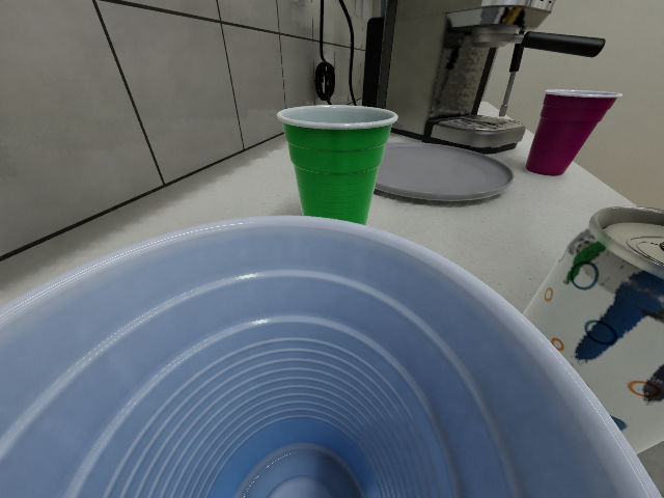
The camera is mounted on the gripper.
Taking depth into account, what's the distance between the gray plate seen at [474, 175] and point [397, 203]?
1: 7.8cm
2: 17.0cm
Answer: 2
How far is the magenta plastic cup seen at [555, 122] from where the picture was taken?
1: 19.7cm
2: 9.9cm
3: 78.0cm
4: 39.2cm
Answer: 4
Please report the distance between the lens and the gray plate seen at [474, 175].
1: 9.2cm
2: 88.1cm
3: 19.5cm
4: 41.5cm
Answer: 4
Which is closer to where the photo was taken from, point [651, 266] or the green plastic cup seen at [328, 151]?
1: the green plastic cup seen at [328, 151]
2: point [651, 266]
Answer: 2
Say the depth of point [270, 74].
1: 114.8cm
2: 81.1cm
3: 162.5cm
4: 57.3cm
Answer: 4
How far does the camera sit from point [628, 105]?
1: 216.7cm
2: 755.1cm
3: 404.5cm
4: 116.1cm
Answer: 4
